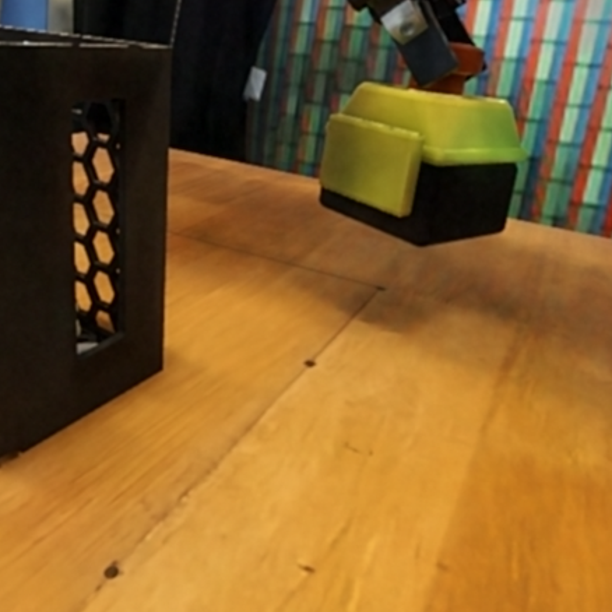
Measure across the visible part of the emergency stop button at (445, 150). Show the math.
Physical size: about 10.7 cm
Edges: (324, 207), (514, 119)
Size in pixels = sqrt((514 - 324)^2 + (207 - 119)^2) = 209 px
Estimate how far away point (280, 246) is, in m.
0.410
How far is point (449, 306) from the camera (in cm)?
34.0
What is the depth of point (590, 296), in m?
0.370
